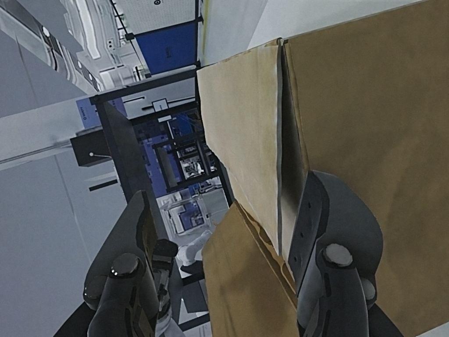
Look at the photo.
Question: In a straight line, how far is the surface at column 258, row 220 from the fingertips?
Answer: 9.9 inches

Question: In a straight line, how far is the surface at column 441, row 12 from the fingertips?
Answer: 5.2 inches

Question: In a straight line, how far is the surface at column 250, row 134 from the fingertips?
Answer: 2.2 inches

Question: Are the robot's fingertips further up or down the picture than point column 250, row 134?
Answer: down

